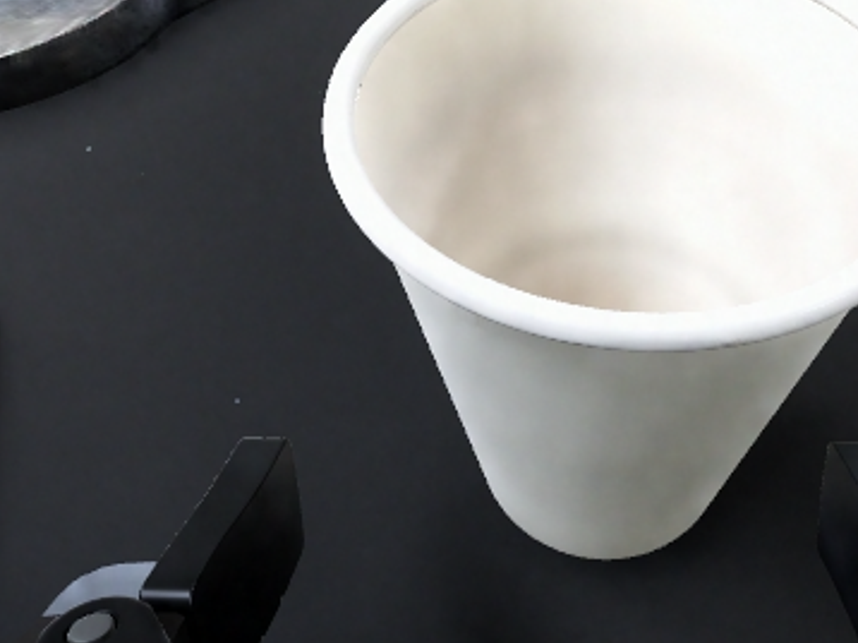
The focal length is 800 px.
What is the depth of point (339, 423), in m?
0.202
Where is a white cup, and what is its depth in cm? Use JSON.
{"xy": [566, 181], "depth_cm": 17.7}
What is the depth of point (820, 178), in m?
0.145
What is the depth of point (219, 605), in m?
0.101
